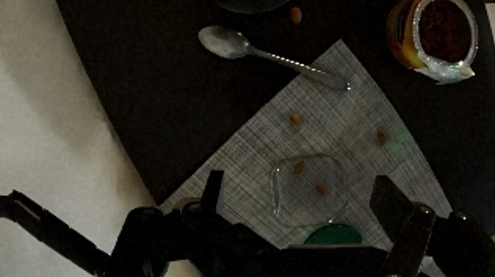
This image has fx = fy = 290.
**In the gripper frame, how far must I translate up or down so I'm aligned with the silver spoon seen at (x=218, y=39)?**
Up: 8.0 centimetres.

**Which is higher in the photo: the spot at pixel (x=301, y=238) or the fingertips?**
The fingertips.

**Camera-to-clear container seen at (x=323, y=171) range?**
33.3 centimetres.

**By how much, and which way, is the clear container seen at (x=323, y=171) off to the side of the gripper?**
Right: 5.9 centimetres.

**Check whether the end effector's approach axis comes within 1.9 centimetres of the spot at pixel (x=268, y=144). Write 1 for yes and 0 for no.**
0

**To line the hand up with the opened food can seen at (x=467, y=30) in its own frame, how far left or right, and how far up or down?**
Right: 20.2 centimetres, up: 11.4 centimetres.

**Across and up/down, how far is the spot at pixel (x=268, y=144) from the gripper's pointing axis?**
Left: 0.7 centimetres, down: 3.5 centimetres.

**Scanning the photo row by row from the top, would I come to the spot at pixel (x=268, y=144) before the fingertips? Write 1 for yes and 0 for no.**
1.

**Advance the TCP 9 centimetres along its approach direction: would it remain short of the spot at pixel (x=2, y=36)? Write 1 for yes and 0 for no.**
0

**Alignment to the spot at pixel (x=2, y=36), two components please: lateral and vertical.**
Left: 25.6 centimetres, up: 10.6 centimetres.

